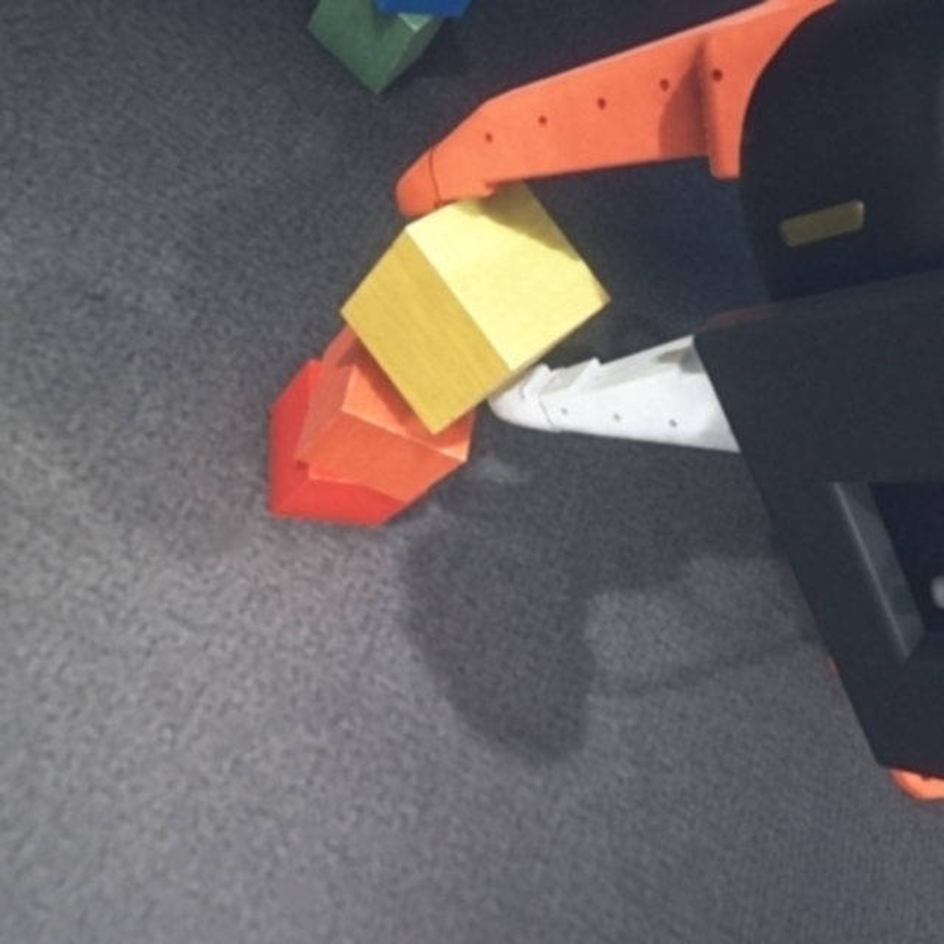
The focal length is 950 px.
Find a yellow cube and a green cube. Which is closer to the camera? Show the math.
Yellow cube: pixel (469, 307), depth ≈ 15.6 cm
Green cube: pixel (369, 44), depth ≈ 28.8 cm
Compare the depths: 15.6 < 28.8
Closer to the camera: yellow cube
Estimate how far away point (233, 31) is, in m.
0.282
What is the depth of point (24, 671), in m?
0.200
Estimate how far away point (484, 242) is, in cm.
16.3
